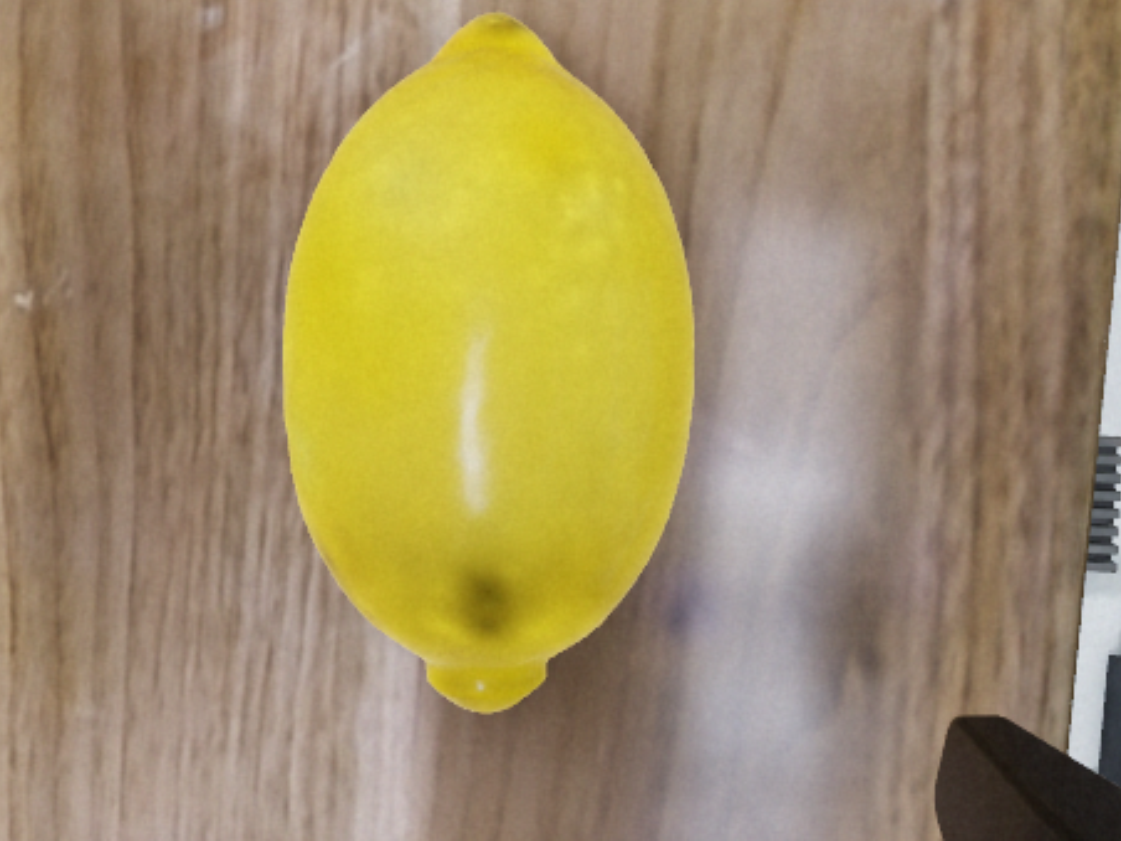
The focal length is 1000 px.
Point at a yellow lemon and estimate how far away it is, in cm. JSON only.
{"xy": [445, 452], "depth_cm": 11.6}
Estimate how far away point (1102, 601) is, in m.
0.714
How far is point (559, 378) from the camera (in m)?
0.117
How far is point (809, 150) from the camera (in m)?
0.165
